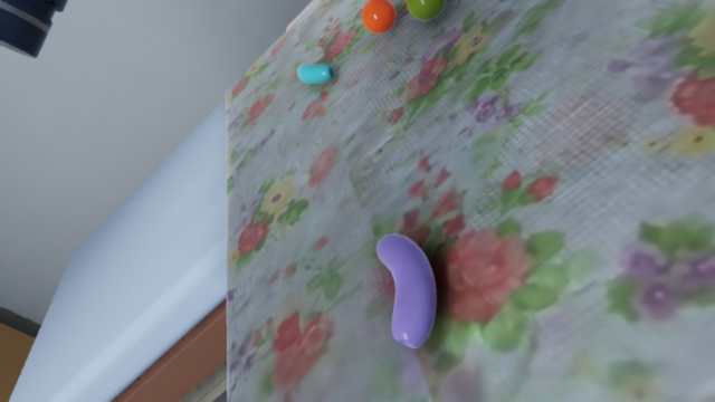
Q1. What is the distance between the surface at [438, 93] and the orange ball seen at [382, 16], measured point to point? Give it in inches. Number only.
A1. 6.0

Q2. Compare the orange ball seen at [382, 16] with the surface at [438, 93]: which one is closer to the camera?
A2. surface at [438, 93]

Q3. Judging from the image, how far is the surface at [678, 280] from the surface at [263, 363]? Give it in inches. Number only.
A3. 8.8

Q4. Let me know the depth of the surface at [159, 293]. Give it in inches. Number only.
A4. 54.8

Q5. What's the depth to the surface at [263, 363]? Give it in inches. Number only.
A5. 11.9

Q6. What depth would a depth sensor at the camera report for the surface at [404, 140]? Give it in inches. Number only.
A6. 13.6

